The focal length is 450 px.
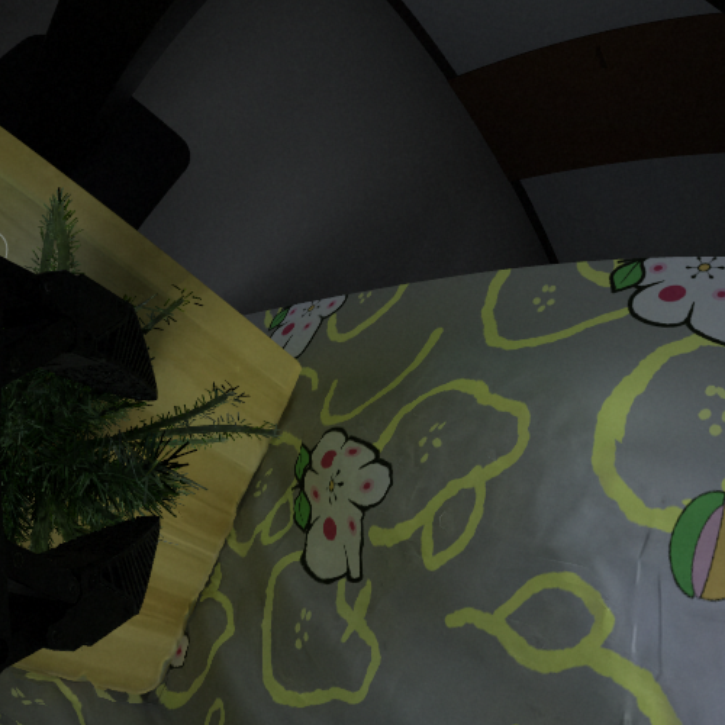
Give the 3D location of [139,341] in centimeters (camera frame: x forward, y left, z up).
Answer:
(15.9, 8.4, 1.0)

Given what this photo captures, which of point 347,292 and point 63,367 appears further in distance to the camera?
point 347,292

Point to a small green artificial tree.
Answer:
(44, 425)

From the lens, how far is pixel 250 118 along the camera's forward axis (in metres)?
1.527

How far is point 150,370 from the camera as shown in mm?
172

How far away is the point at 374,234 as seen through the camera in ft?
6.583

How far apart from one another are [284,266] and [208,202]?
37.4cm

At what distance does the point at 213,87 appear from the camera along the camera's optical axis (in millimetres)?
1411

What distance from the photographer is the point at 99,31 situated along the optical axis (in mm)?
418

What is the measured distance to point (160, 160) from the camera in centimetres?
96.2

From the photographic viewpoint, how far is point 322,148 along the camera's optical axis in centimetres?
179.0

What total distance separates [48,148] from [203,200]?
73.3cm

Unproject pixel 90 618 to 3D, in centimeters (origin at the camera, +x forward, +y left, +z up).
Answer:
(9.9, 7.8, -7.2)

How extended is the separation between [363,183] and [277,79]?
60.6 cm

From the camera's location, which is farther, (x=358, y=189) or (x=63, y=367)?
(x=358, y=189)

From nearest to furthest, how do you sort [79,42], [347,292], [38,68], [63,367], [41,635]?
1. [41,635]
2. [63,367]
3. [79,42]
4. [38,68]
5. [347,292]

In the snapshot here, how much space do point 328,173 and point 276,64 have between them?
54.1cm

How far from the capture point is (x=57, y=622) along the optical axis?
0.273ft
